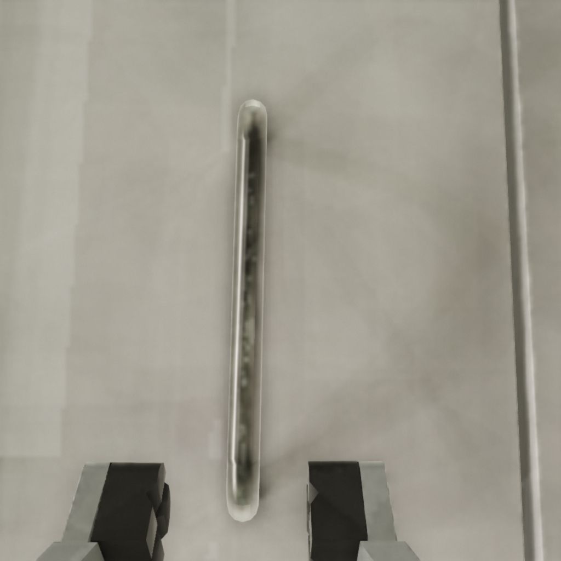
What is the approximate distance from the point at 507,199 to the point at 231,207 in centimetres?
8.3

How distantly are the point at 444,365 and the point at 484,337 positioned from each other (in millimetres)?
15

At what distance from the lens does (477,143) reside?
18.6cm

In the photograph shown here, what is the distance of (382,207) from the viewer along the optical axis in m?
0.181

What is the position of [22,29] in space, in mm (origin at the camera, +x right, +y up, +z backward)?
(-79, 77, -186)

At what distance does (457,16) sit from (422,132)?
0.041 meters

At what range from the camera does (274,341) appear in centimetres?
17.4

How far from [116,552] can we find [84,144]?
120mm

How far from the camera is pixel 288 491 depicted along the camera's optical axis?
0.167 metres

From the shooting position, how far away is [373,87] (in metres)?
0.187

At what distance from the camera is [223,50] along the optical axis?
0.615 feet

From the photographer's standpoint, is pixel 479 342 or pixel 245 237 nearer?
pixel 245 237

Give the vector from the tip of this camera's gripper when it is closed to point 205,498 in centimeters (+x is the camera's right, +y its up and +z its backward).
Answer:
(-1.2, -2.1, -4.3)

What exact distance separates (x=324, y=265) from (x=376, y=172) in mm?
33

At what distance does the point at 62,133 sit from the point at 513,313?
14.6 cm

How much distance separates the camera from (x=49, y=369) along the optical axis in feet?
0.559

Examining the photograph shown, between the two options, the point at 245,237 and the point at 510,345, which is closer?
the point at 245,237

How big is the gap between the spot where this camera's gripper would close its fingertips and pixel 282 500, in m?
0.050

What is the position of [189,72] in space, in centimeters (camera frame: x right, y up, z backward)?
(-2.8, 6.4, -18.6)

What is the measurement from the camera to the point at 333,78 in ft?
0.615

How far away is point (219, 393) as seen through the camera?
171mm

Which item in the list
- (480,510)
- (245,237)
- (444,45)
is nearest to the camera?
(245,237)

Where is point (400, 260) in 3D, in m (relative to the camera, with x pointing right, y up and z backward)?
(0.035, 0.006, -0.179)

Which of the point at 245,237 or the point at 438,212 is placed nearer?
the point at 245,237

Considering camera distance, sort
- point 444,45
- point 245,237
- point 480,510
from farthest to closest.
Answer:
1. point 444,45
2. point 480,510
3. point 245,237

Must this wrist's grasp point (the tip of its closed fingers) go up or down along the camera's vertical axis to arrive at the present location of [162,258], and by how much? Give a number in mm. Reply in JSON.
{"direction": "up", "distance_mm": 45}

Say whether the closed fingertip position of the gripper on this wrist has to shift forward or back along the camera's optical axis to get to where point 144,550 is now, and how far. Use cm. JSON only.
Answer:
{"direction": "back", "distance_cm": 1.8}
